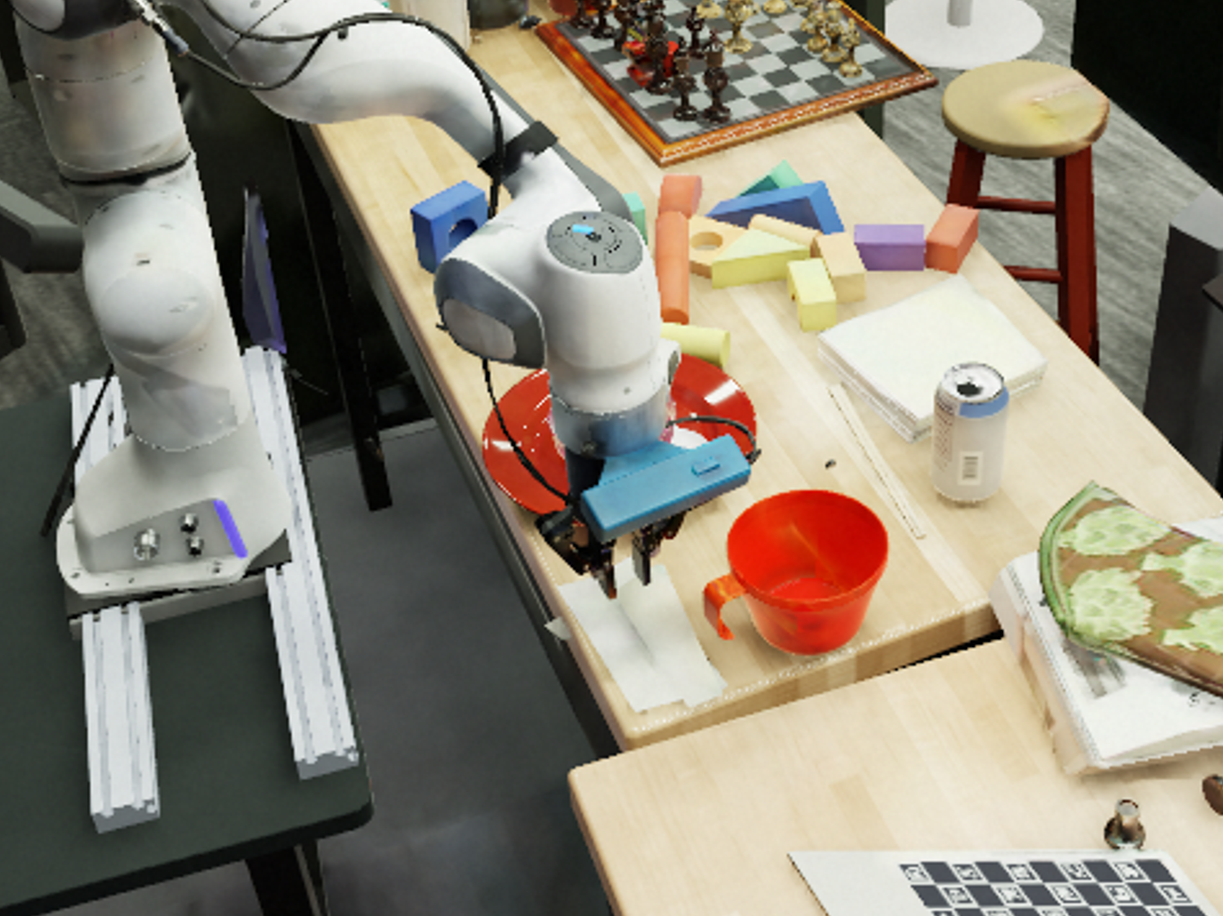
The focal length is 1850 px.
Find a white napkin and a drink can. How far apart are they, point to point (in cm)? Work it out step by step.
White napkin: pixel (674, 659), depth ≈ 152.5 cm
Drink can: pixel (976, 447), depth ≈ 163.5 cm
Difference across the image ≈ 30.9 cm
Depth difference = 163.5 - 152.5 = 11.0 cm
Distance = √(difference across the image² + depth difference²) = √(30.9² + 11.0²) = 32.8 cm
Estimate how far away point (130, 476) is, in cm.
174.5
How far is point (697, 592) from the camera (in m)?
1.601
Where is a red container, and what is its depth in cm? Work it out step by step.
Location: (798, 563)
Edge pixels: (768, 641), (832, 490)
Span in pixels = √((832 - 768)² + (641 - 490)²) = 164 px
Actual span ≈ 13.9 cm
Depth = focal length × actual span / span in pixels = 1850 × 13.9 / 164 = 156.8 cm
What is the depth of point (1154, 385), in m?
2.960
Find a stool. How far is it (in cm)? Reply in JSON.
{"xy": [1033, 122], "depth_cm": 265.9}
